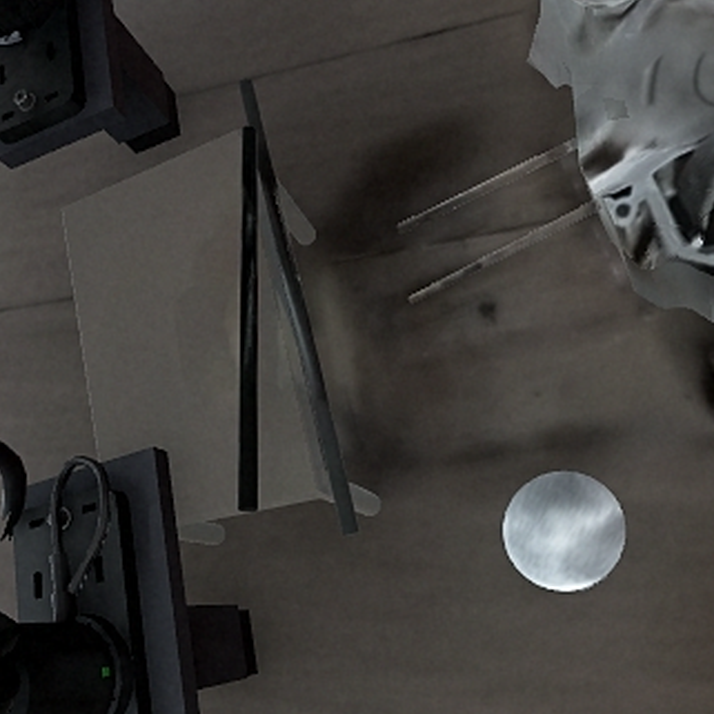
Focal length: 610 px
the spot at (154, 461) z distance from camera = 14.1 inches
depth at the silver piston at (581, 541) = 11.5 inches
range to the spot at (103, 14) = 19.8 inches
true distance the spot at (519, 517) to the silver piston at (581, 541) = 1.4 inches
